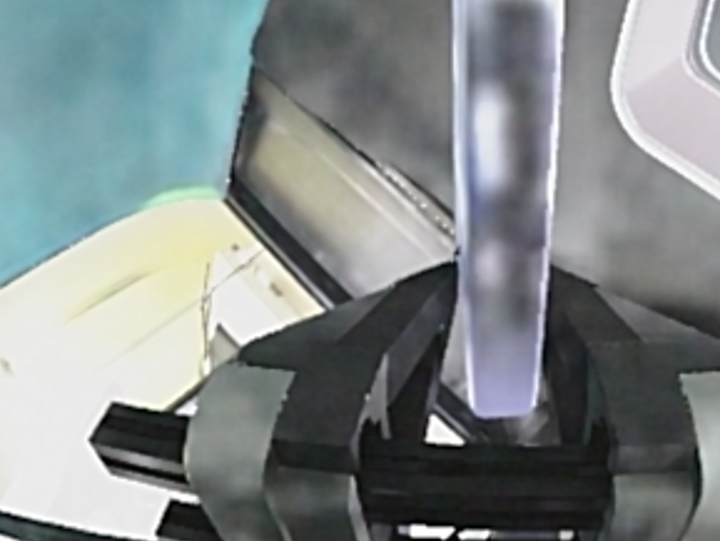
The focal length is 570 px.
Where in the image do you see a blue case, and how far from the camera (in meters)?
(502, 108), 0.100 meters

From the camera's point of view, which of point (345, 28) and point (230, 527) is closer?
point (230, 527)

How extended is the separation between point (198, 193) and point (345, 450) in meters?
0.45

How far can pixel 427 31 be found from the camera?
0.30 metres

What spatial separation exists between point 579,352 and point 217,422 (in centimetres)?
5.7

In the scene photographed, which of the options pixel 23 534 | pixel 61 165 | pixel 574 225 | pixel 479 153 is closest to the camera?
pixel 23 534

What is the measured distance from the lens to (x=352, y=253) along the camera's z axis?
0.46m

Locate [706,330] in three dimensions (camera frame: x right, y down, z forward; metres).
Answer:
(0.185, 0.036, 0.268)

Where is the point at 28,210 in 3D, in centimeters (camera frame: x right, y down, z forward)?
(-24.4, -3.7, 37.1)

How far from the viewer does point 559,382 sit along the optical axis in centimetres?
12.2

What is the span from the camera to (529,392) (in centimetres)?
14.0

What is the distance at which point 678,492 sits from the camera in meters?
0.06

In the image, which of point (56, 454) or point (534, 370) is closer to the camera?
point (56, 454)

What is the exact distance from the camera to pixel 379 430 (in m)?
0.09

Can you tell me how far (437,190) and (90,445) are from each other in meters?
0.28

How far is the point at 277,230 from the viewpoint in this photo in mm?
504

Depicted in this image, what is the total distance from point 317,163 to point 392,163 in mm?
101

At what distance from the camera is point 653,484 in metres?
0.07
